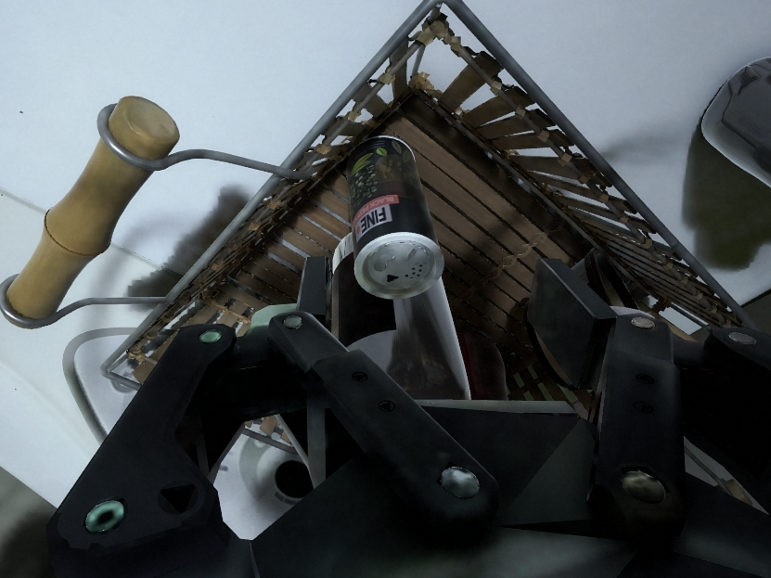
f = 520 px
Along the line the hand is pointing, how far ahead of the fingertips does the pepper shaker at pixel (x=376, y=169) lie in m? Along where the gripper points, the separation between its tips and the pepper shaker at pixel (x=376, y=169) is 0.115 meters.
Moving forward 0.12 meters along where it's aimed, does the hand stay short of the point at (x=421, y=261)? Reply YES or NO. NO.
The gripper should point straight at the pepper shaker at pixel (x=376, y=169). How far must it move in each in-plane direction in m? The in-plane displacement between the gripper axis and the pepper shaker at pixel (x=376, y=169) amounts to 0.008 meters left and 0.006 meters up.
What horizontal-and-vertical displacement aligns the gripper with the point at (x=16, y=364) in m? For a straight-on approach to the point at (x=16, y=364), shift the end effector 0.214 meters left and 0.104 meters down.
How far does the hand have to reach forward to get level with the point at (x=16, y=364) in m? The remaining forward travel before the fingers are even with the point at (x=16, y=364) is 0.095 meters.
Would the tool's pointing direction hit within 0.015 meters of the point at (x=421, y=261)? Reply YES or NO. NO.
